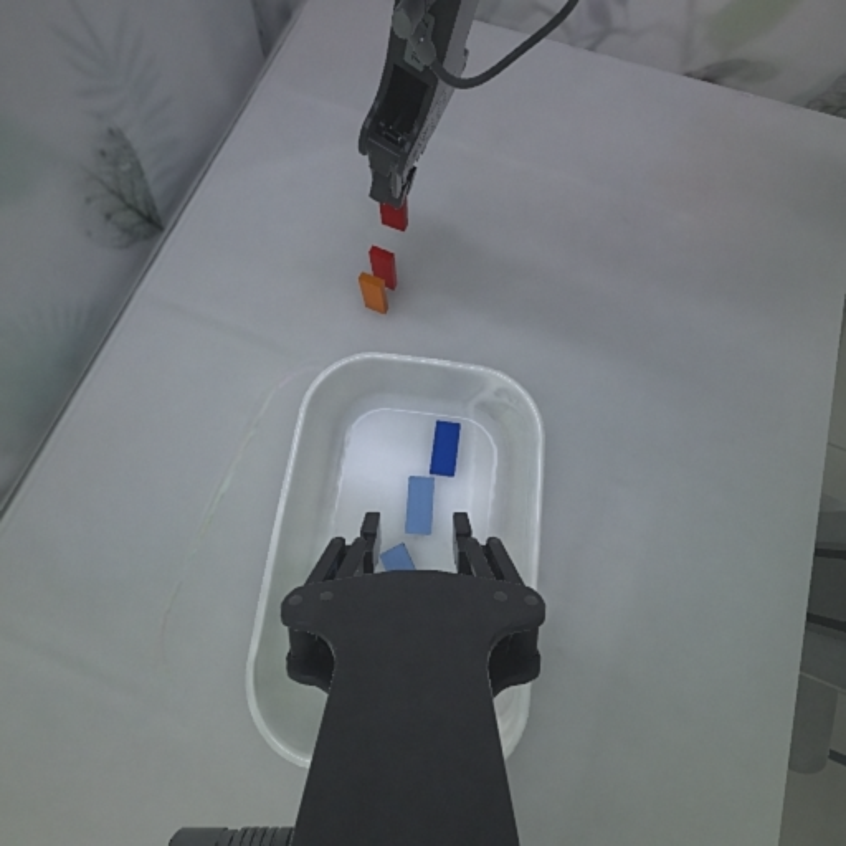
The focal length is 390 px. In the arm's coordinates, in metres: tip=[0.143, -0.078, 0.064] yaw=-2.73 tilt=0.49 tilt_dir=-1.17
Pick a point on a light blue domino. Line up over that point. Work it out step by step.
Light blue domino: at (413, 501)
Where the gripper would land: (417, 525)
Gap right in the picture ≈ -0.003 m
Gap up in the picture ≈ 0.018 m
Picture right, in the arm's axes = (cos(yaw), sin(yaw)) = (cos(-2.73), sin(-2.73)) = (-0.916, -0.400)
Picture up, in the arm's axes = (-sin(yaw), cos(yaw)) = (0.400, -0.916)
Move = gap right · picture right + gap up · picture up = -0.003 · (-0.916, -0.400) + 0.018 · (0.400, -0.916) = (0.010, -0.015) m
New position = tip + move = (0.143, -0.078) + (0.010, -0.015) = (0.153, -0.093) m
Distance to move = √(0.010² + (-0.015)²) = 0.018 m
Already lined up (within 0.02 m)? 0.018 < 0.02, so yes
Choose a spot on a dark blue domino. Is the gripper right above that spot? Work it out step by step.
Dark blue domino: at (443, 465)
Where the gripper would land: (417, 525)
Gap right in the picture ≈ 0.020 m
Gap up in the picture ≈ 0.045 m
Picture right, in the arm's axes = (cos(yaw), sin(yaw)) = (cos(-2.73), sin(-2.73)) = (-0.916, -0.400)
Picture up, in the arm's axes = (-sin(yaw), cos(yaw)) = (0.400, -0.916)
Move = gap right · picture right + gap up · picture up = 0.020 · (-0.916, -0.400) + 0.045 · (0.400, -0.916) = (0.000, -0.049) m
New position = tip + move = (0.143, -0.078) + (0.000, -0.049) = (0.143, -0.127) m
Distance to move = √(0.000² + (-0.049)²) = 0.049 m
Lined up (within 0.02 m)? 0.049 ≥ 0.02, so no
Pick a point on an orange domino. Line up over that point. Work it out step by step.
Orange domino: at (375, 286)
Where the gripper would land: (417, 525)
Gap right in the picture ≈ -0.033 m
Gap up in the picture ≈ 0.179 m
Picture right, in the arm's axes = (cos(yaw), sin(yaw)) = (cos(-2.73), sin(-2.73)) = (-0.916, -0.400)
Picture up, in the arm's axes = (-sin(yaw), cos(yaw)) = (0.400, -0.916)
Move = gap right · picture right + gap up · picture up = -0.033 · (-0.916, -0.400) + 0.179 · (0.400, -0.916) = (0.102, -0.151) m
New position = tip + move = (0.143, -0.078) + (0.102, -0.151) = (0.245, -0.229) m
Distance to move = √(0.102² + (-0.151)²) = 0.182 m
Already lined up (within 0.02 m)? 0.182 ≥ 0.02, so no
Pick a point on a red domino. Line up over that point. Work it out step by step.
Red domino: at (384, 263)
Where the gripper would land: (417, 525)
Gap right in the picture ≈ -0.028 m
Gap up in the picture ≈ 0.204 m
Picture right, in the arm's axes = (cos(yaw), sin(yaw)) = (cos(-2.73), sin(-2.73)) = (-0.916, -0.400)
Picture up, in the arm's axes = (-sin(yaw), cos(yaw)) = (0.400, -0.916)
Move = gap right · picture right + gap up · picture up = -0.028 · (-0.916, -0.400) + 0.204 · (0.400, -0.916) = (0.107, -0.176) m
New position = tip + move = (0.143, -0.078) + (0.107, -0.176) = (0.250, -0.254) m
Distance to move = √(0.107² + (-0.176)²) = 0.206 m
Already lined up (within 0.02 m)? 0.206 ≥ 0.02, so no
